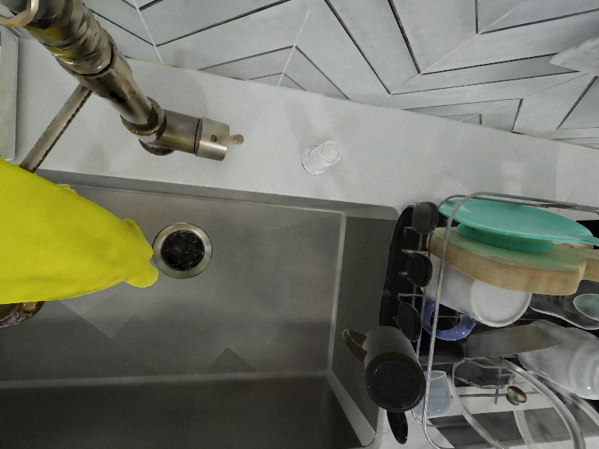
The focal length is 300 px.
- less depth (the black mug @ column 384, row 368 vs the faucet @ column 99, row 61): faucet
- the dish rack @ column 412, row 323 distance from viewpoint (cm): 34
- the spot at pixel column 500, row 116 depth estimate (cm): 45
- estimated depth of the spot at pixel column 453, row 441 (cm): 38
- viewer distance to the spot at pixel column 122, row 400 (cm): 55
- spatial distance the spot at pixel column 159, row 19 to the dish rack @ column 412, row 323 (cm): 41
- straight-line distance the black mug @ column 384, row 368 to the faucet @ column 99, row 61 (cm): 36
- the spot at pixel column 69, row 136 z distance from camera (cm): 36
